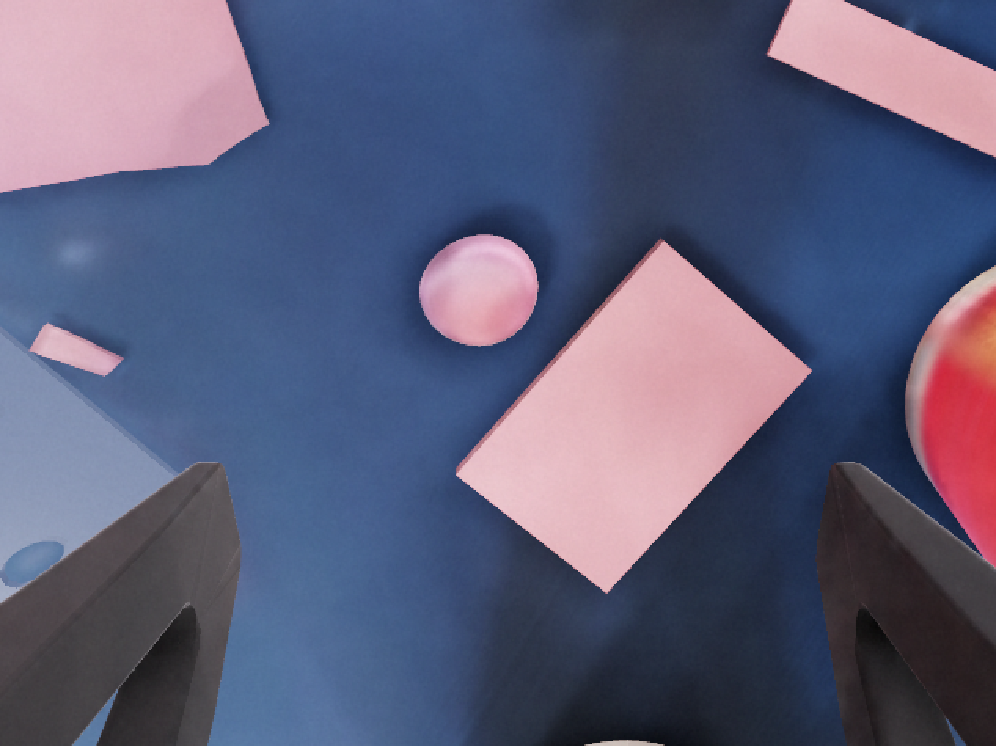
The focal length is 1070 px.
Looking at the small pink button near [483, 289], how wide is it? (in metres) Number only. 0.019
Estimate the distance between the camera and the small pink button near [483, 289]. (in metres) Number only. 0.174
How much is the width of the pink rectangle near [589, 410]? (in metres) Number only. 0.035
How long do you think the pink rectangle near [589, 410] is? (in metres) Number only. 0.053
